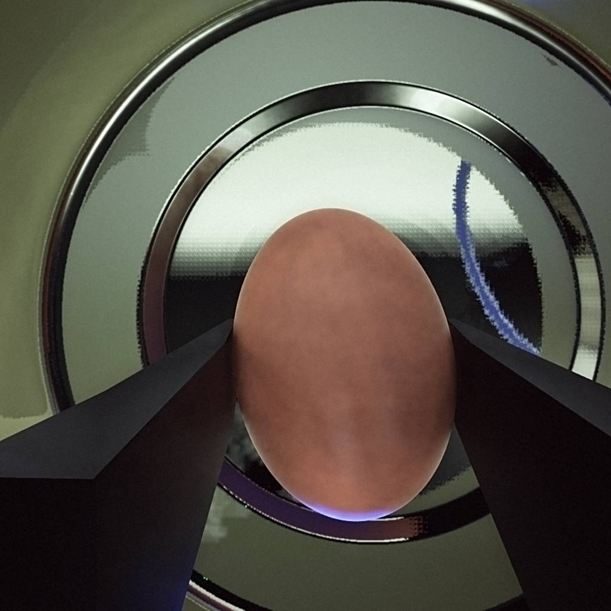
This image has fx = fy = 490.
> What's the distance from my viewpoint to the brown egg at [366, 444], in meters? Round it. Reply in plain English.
Approximately 0.08 m.
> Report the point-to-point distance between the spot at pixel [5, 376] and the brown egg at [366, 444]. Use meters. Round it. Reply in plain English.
Estimated: 0.10 m.
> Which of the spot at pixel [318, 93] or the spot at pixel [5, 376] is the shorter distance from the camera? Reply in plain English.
The spot at pixel [5, 376].
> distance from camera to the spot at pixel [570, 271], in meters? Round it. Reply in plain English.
0.15 m from the camera.
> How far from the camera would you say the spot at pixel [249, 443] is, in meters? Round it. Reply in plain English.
Looks like 0.15 m.
